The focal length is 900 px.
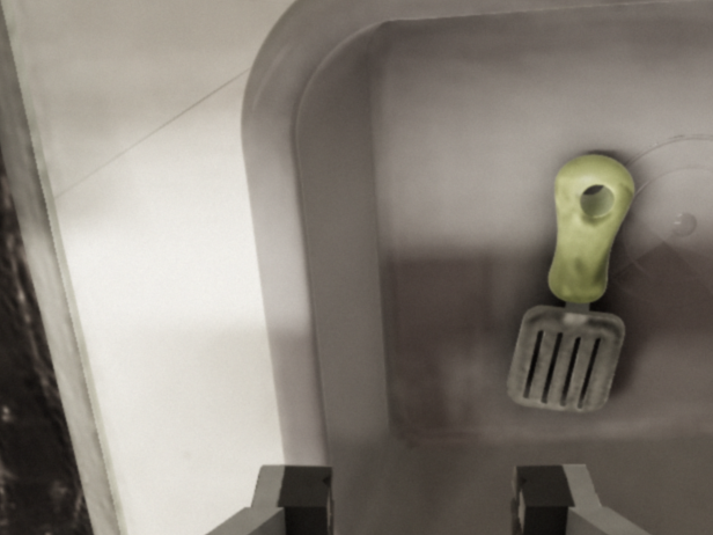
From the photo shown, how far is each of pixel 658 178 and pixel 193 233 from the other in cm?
14.6

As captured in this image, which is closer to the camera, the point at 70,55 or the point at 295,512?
the point at 295,512

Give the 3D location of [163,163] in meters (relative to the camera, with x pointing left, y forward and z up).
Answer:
(0.046, 0.224, 0.024)

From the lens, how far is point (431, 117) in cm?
27.9

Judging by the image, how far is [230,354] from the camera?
0.788ft

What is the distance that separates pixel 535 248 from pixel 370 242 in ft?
0.177

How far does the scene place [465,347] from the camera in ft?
1.000

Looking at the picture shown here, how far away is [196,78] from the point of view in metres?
0.216

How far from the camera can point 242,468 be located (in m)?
0.252

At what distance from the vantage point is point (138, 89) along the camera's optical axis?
0.218 m

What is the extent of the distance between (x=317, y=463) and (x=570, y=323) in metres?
0.094

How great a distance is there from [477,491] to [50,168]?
6.43 inches

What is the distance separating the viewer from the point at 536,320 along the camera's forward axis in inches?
11.15

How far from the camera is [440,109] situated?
0.913 feet

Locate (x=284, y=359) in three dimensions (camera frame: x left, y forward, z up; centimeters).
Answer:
(1.9, 23.4, -2.4)
